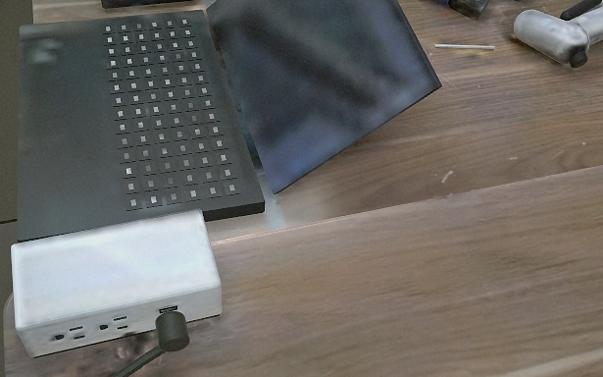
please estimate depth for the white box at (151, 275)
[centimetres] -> 49.7 centimeters
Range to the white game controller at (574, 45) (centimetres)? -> 82.3 centimeters
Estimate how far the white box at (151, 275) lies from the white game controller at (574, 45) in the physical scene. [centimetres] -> 58.2 centimeters
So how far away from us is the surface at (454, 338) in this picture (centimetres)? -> 54.0 centimeters
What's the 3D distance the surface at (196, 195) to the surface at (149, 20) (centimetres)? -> 26.5 centimeters
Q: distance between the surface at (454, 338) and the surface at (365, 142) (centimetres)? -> 27.3 centimeters
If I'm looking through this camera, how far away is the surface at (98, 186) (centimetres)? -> 66.5 centimeters
